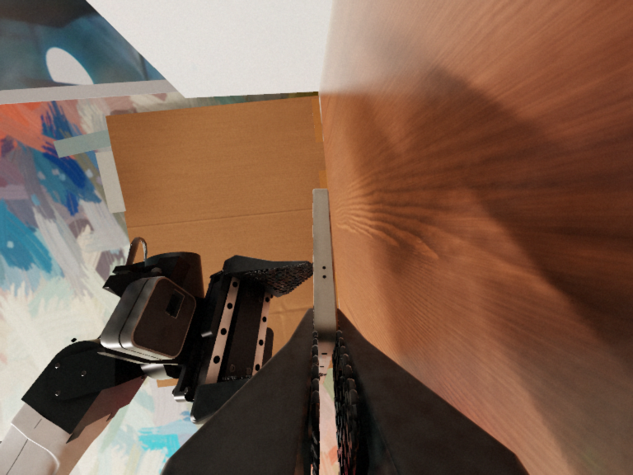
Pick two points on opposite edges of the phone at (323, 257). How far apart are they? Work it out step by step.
True size: about 9.3 cm
Endpoints: (321, 189), (327, 370)
Apparent size = sqrt((327 - 321)^2 + (370 - 189)^2) = 181 px
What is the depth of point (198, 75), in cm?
52.3
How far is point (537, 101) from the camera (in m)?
0.081
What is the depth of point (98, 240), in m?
0.673
